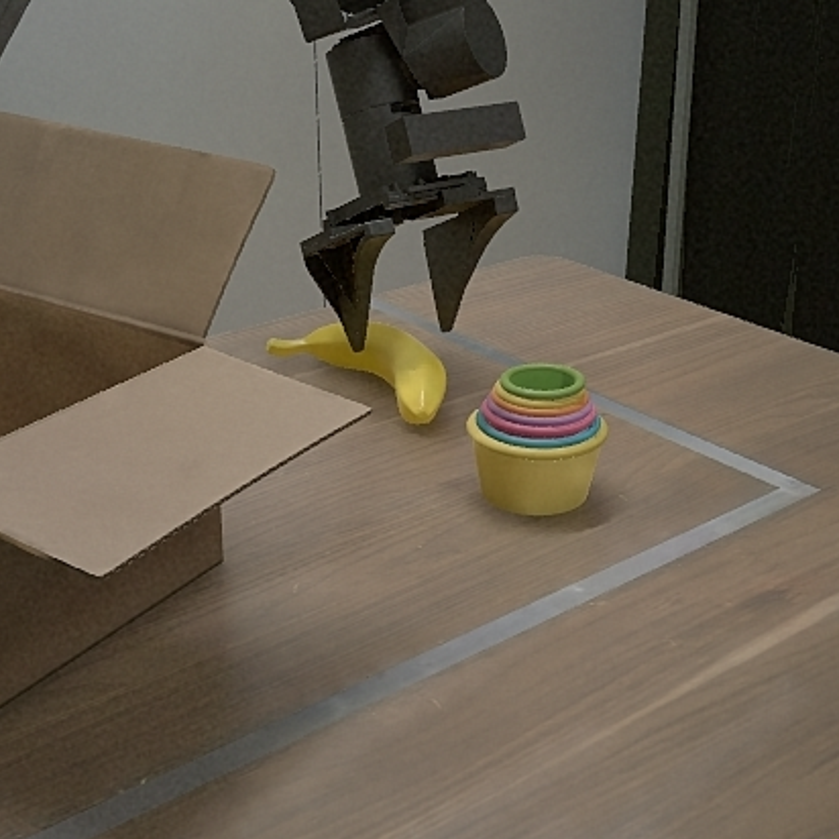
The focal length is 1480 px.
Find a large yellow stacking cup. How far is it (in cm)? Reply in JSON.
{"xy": [514, 469], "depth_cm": 87.8}
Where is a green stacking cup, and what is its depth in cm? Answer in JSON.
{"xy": [534, 385], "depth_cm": 91.2}
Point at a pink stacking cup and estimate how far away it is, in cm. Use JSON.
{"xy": [530, 430], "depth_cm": 86.9}
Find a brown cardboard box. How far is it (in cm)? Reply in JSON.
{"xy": [47, 457], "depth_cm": 65.1}
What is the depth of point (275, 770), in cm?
66.7
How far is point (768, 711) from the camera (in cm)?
71.5
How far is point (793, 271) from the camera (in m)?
2.550
